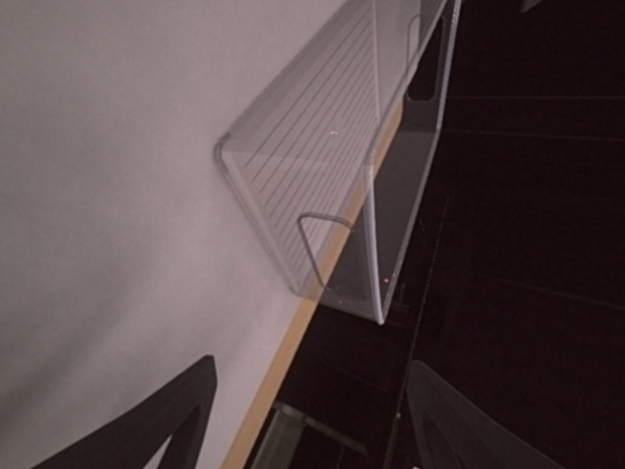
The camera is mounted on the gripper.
What's the distance from my viewpoint to the clear plastic bin at pixel 337,225, in meters?
=> 0.29m
Distance from the point at 542,239 to the clear plastic bin at pixel 337,225, in meters?
=> 1.35m
What's farther from the viewpoint: the point at 546,221 or the point at 400,443?
=> the point at 400,443
How far from the camera would you say the point at 157,311 is, in meters?
=> 0.13m
